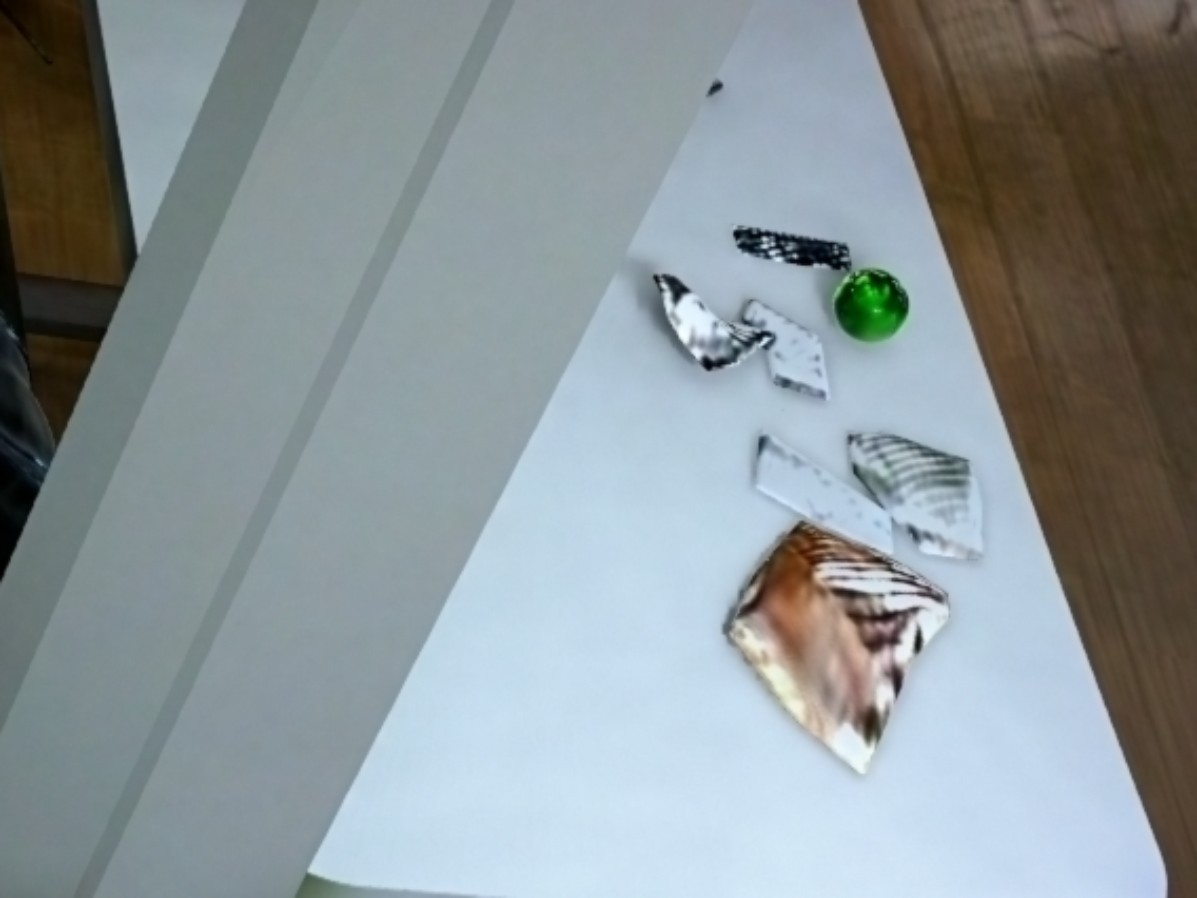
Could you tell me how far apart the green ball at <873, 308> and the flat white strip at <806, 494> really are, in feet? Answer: 0.7 ft
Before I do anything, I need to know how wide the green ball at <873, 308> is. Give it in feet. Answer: 0.2 ft
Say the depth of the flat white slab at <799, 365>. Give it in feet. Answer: 12.6 ft
